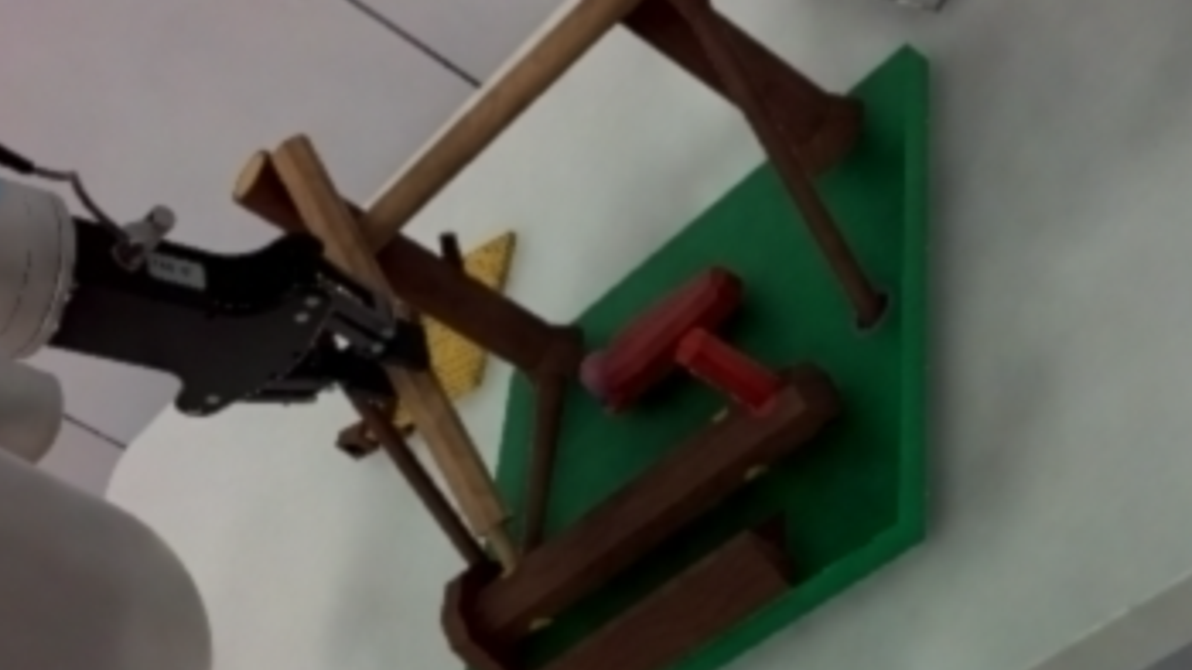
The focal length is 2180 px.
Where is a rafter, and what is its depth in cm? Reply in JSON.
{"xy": [452, 435], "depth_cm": 82.1}
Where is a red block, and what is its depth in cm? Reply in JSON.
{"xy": [729, 364], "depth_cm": 71.1}
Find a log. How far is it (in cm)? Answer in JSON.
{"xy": [671, 490], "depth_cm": 75.7}
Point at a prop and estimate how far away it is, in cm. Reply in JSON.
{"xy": [780, 148], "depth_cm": 73.4}
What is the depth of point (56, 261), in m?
0.702
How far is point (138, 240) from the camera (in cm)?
70.8
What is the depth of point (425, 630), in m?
0.953
